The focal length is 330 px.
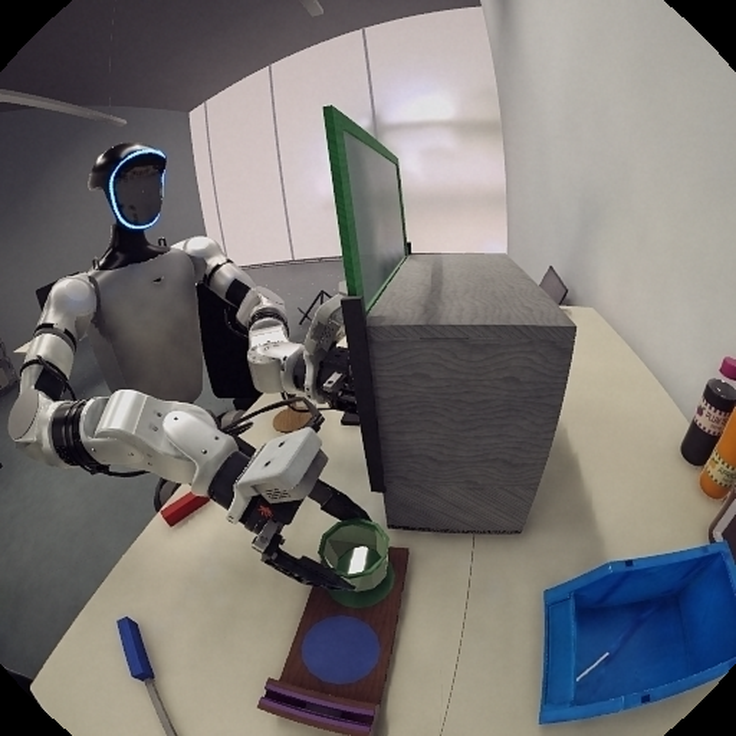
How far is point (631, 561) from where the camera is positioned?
0.525 feet

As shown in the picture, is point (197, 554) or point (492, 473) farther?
point (197, 554)

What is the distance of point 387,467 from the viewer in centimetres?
27.7

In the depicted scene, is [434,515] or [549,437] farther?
[434,515]

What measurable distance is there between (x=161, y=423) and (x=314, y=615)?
0.699ft

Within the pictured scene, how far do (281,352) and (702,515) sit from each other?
568 mm

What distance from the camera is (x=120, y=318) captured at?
0.37m

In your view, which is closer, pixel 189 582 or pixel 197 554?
pixel 189 582

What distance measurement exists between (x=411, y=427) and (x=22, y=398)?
38.9 cm

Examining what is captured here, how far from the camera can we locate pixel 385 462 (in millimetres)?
274

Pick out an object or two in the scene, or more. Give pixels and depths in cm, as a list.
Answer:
- large beaker [352, 552]: 27.5 cm
- blue bin [601, 615]: 17.9 cm
- brown wooden stand [324, 673]: 17.9 cm
- oven [473, 453]: 24.8 cm

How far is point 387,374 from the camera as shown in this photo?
9.07 inches

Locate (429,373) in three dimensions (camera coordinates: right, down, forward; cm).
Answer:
(4.2, 0.3, 22.2)

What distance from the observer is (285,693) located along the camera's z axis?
0.15 m

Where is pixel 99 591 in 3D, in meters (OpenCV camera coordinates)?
(-0.326, 0.271, 0.230)

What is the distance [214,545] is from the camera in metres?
0.31

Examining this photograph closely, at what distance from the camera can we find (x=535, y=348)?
19.5 centimetres

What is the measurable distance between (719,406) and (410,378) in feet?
1.38
